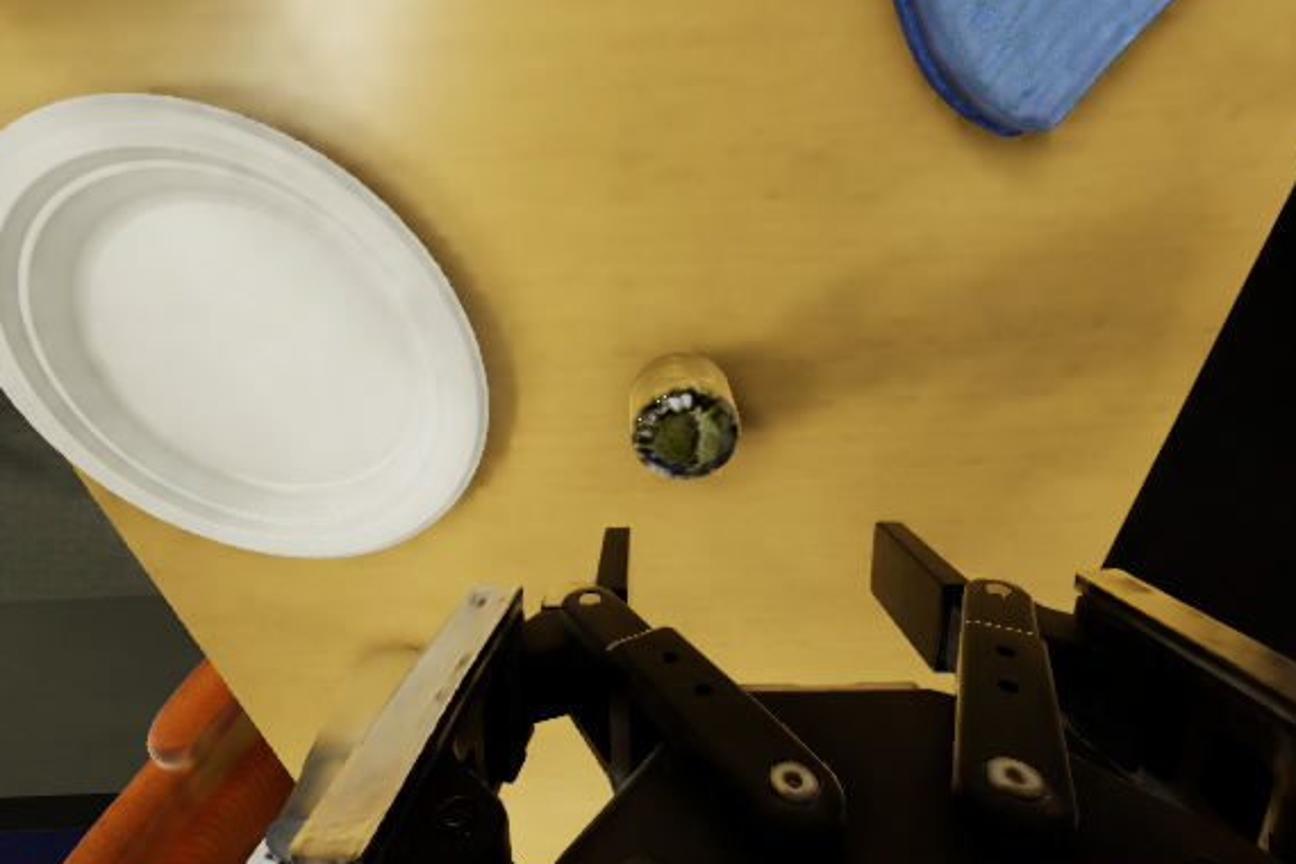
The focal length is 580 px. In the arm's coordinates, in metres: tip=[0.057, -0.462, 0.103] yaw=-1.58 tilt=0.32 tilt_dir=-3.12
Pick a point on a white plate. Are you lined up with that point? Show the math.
White plate: at (317, 349)
Spot straight below the gripper: (727, 459)
Offset right in the image ~ -0.149 m
Offset up in the image ~ 0.036 m
Image right, in the arm's axes = (cos(yaw), sin(yaw)) = (cos(-1.58), sin(-1.58)) = (-0.009, -1.000)
Image up, in the arm's axes = (-sin(yaw), cos(yaw)) = (1.000, -0.009)
Move = offset right * image right + offset up * image up = -0.149 * (-0.009, -1.000) + 0.036 * (1.000, -0.009) = (0.037, 0.149) m
Goal = tip + move = (0.057, -0.462) + (0.037, 0.149) = (0.094, -0.313) m
Distance to move = sqrt(0.037**2 + 0.149**2) = 0.154 m
Lined up (within 0.02 m)? 0.154 >= 0.02, so no
